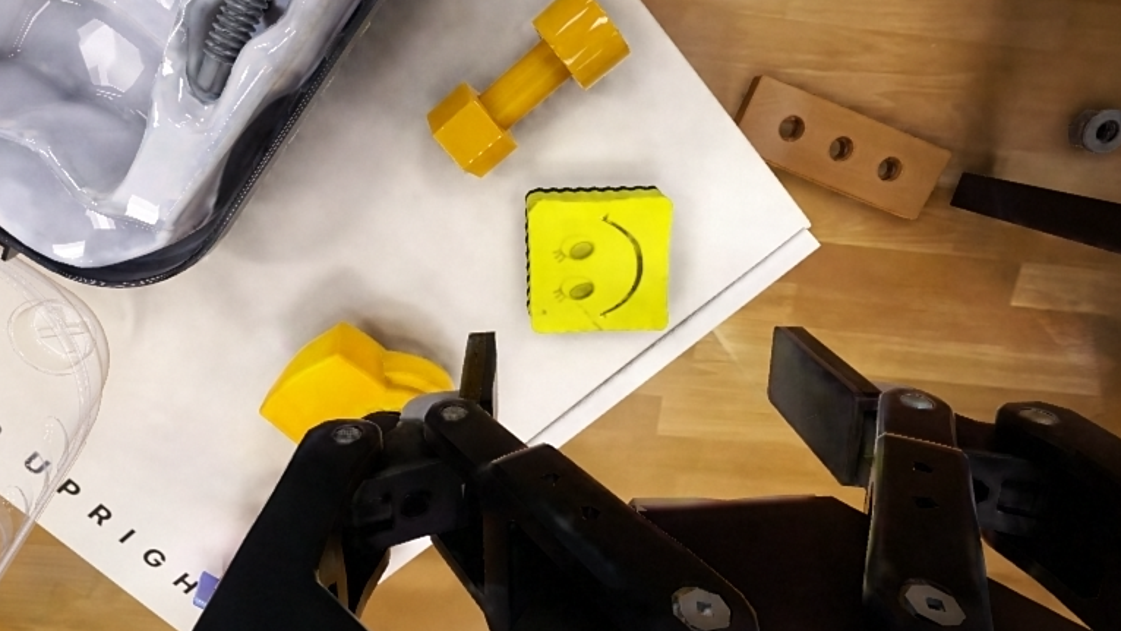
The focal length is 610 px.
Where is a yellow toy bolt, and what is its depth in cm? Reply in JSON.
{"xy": [454, 120], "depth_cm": 19.7}
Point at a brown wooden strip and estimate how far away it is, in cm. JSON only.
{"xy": [855, 172], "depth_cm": 33.3}
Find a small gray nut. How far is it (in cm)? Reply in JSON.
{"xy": [1085, 131], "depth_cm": 33.0}
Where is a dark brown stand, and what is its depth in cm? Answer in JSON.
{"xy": [1079, 218], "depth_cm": 27.2}
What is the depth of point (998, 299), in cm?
36.6
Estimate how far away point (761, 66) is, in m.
0.33
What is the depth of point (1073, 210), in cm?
27.5
